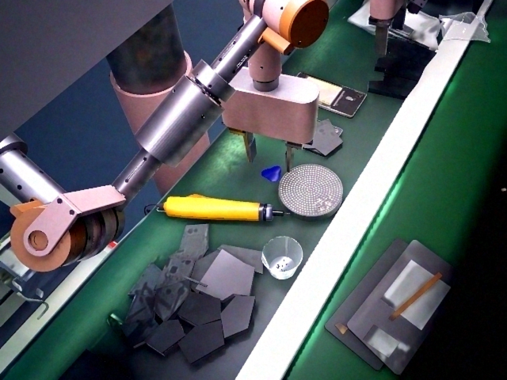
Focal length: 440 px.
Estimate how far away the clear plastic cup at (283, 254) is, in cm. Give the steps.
Actual span ≈ 6.6 cm
Endpoints: (268, 270), (296, 241)
Apparent span = √((296 − 268)² + (270 − 241)²) = 40 px
Distance from the camera = focal length × actual span ÷ apparent span = 440 × 6.6 ÷ 40 = 72.6 cm
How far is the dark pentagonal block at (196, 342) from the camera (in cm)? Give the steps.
Actual span ≈ 6.5 cm
Endpoints: (182, 351), (222, 328)
Apparent span = √((222 − 182)² + (351 − 328)²) = 46 px
Distance from the camera = focal length × actual span ÷ apparent span = 440 × 6.5 ÷ 46 = 62.2 cm
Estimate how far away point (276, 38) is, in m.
0.454
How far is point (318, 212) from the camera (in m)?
0.751
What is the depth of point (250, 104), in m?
0.603
